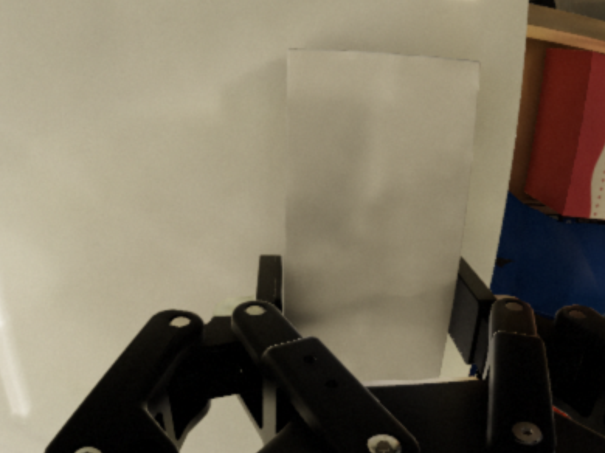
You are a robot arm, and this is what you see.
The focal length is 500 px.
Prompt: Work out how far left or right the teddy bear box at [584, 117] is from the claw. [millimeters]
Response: It comes to 199 mm to the right.

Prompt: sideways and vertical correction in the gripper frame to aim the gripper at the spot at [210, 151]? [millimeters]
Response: You'd move 55 mm to the left and 39 mm up.

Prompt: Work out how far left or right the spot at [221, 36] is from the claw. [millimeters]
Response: It comes to 49 mm to the left.

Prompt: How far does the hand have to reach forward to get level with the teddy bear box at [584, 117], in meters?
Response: 0.166 m or so.

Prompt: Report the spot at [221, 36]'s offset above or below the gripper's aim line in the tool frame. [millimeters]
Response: The gripper should go 84 mm up.

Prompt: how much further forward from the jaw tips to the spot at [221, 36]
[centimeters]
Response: Close to 3.4 cm.

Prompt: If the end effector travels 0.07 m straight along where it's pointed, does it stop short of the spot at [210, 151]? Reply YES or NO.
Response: NO

